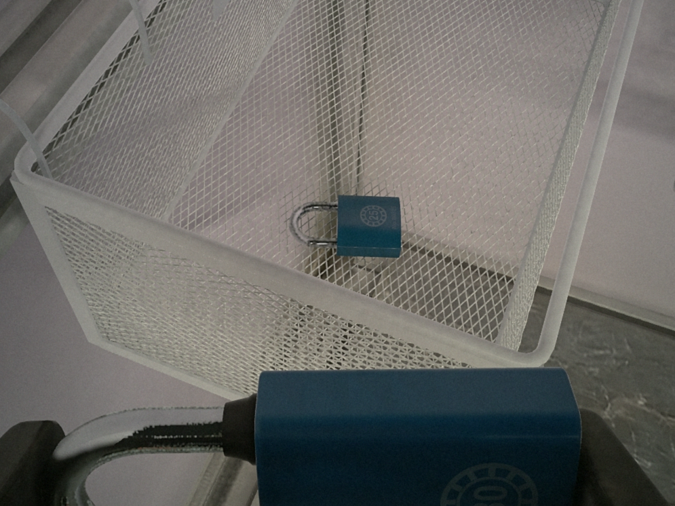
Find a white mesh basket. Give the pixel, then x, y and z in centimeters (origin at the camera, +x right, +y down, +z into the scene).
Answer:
[89,207], at (-6.1, -1.1, 19.0)

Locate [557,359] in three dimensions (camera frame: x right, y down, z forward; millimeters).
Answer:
(167, 81, 589)

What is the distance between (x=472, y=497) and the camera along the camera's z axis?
0.08 m

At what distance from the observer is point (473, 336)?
0.583ft

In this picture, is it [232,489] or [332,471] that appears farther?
[232,489]

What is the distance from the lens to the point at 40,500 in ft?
0.30

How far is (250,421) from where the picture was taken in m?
0.08

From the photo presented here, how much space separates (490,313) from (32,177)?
46.5 centimetres

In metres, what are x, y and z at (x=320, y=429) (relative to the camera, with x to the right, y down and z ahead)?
(-0.002, 0.018, 0.081)

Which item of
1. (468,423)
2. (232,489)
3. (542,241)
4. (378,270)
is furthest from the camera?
(378,270)

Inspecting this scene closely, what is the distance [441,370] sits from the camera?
0.284 ft

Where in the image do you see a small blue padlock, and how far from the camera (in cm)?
(355, 235), 29.2 cm

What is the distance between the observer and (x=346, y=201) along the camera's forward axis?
300mm

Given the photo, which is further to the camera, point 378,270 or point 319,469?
point 378,270

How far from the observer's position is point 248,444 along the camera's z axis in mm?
84

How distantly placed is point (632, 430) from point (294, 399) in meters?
0.54

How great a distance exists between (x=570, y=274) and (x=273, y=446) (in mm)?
125

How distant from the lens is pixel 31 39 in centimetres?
22.3

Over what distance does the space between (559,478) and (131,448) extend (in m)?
0.05
